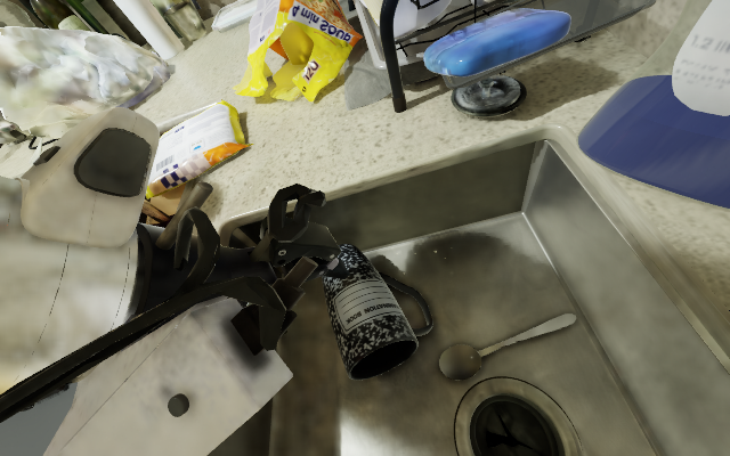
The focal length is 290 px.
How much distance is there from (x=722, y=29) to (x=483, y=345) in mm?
315

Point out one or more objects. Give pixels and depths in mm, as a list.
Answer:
- white cylinder [167, 39]: 799 mm
- yellow white packet [184, 144]: 438 mm
- tall speckled mug [370, 314]: 310 mm
- blue sponge [481, 40]: 252 mm
- spoon [451, 366]: 333 mm

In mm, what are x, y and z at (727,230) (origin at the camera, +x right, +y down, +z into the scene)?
(253, 2, 199)

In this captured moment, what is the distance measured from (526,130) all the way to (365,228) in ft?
0.742

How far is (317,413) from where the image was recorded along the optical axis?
0.348 meters

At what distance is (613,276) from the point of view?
25.7cm

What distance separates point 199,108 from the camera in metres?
0.584

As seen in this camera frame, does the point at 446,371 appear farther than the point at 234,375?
Yes

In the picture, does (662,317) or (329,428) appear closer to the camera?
(662,317)

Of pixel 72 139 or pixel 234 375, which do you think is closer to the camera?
pixel 234 375

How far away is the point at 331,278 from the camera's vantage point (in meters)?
0.360

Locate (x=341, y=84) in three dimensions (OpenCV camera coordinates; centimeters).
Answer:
(-3.8, -23.3, 46.4)

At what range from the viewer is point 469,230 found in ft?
1.389

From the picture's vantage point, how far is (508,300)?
1.178 feet

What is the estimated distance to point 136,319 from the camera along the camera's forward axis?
75 millimetres

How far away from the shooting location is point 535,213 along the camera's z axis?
0.379m

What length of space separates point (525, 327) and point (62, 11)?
139.3cm

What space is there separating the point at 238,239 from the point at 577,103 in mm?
429
